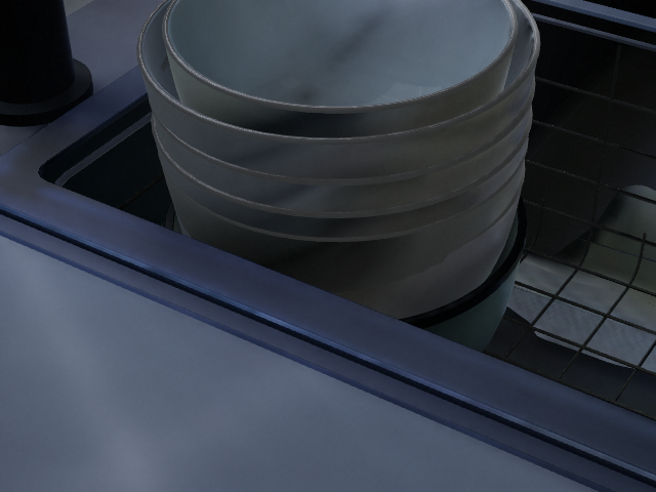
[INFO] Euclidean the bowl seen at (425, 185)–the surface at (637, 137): 48 centimetres
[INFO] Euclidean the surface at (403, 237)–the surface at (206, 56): 11 centimetres
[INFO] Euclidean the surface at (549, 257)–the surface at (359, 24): 15 centimetres
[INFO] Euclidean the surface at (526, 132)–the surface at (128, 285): 14 centimetres
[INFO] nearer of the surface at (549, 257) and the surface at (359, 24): the surface at (359, 24)
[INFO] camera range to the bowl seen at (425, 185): 43 centimetres
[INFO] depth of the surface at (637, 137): 87 centimetres
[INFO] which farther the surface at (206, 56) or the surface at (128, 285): the surface at (206, 56)
